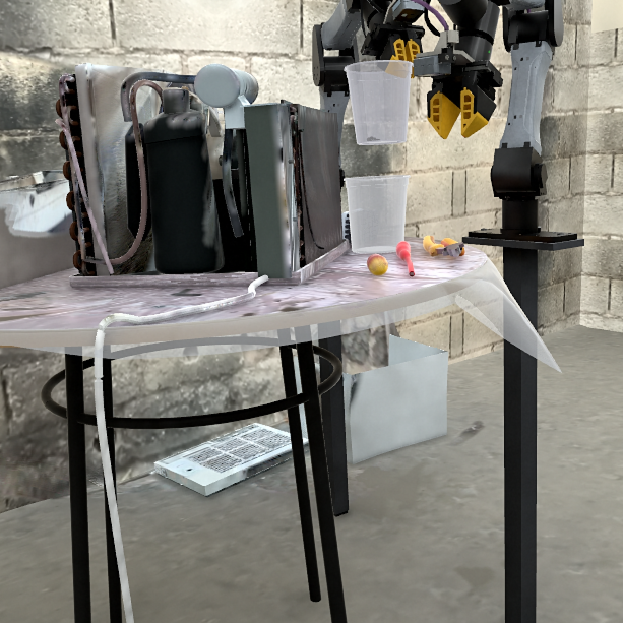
Estimate the camera's range to the yellow handled pliers seen at (447, 247).
~1149 mm

Is the white cord seen at (104, 449) nearer to the camera than the translucent plastic cup seen at (370, 103), or the other way round?
The white cord

Kindly provide the distance between the white cord seen at (104, 449) and the translucent plastic cup seen at (370, 103).
~743 mm

